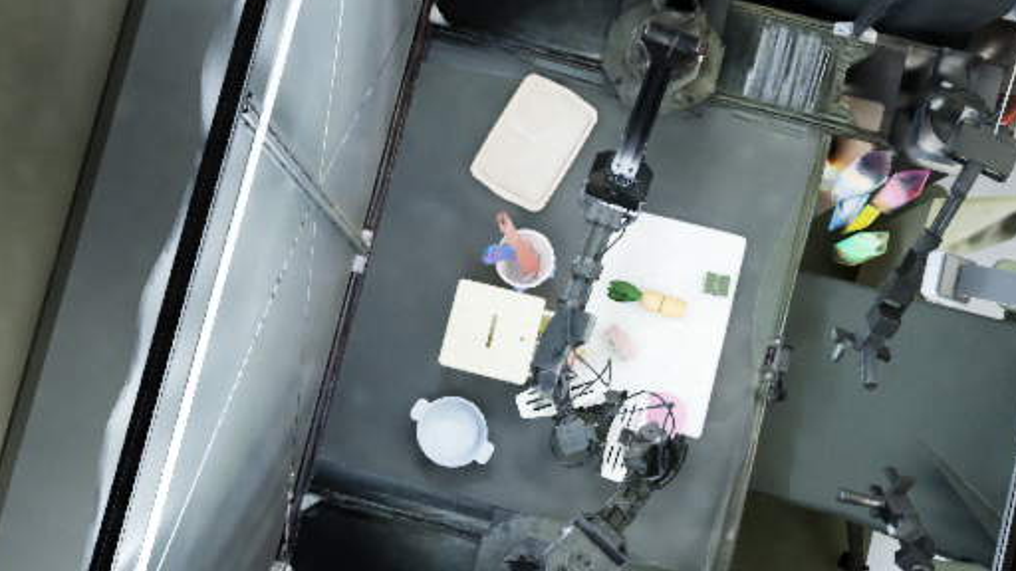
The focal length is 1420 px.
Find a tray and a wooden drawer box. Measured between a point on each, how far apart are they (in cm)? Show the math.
Tray: pixel (536, 125), depth ≈ 256.1 cm
Wooden drawer box: pixel (483, 318), depth ≈ 242.3 cm
Gap in the image plane ≈ 35.6 cm
Depth gap = 256.1 - 242.3 = 13.8 cm
Total distance = sqrt(gap in the image plane^2 + depth gap^2) = sqrt(35.6^2 + 13.8^2) = 38.2 cm
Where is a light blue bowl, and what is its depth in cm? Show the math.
Location: (465, 429)
Opposite edges: (449, 396), (455, 465)
Apparent size = sqrt((455 - 449)^2 + (465 - 396)^2) = 69 px
Physical size ≈ 12.1 cm
Depth = focal length * physical size / apparent size = 1420 * 12.1 / 69 = 249.0 cm
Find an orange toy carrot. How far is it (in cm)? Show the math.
Location: (622, 290)
Opposite edges: (608, 287), (660, 303)
Apparent size = sqrt((660 - 608)^2 + (303 - 287)^2) = 54 px
Physical size ≈ 9.5 cm
Depth = focal length * physical size / apparent size = 1420 * 9.5 / 54 = 249.8 cm
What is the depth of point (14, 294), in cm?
305.9
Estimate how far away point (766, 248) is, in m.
2.521
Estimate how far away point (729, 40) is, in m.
2.565
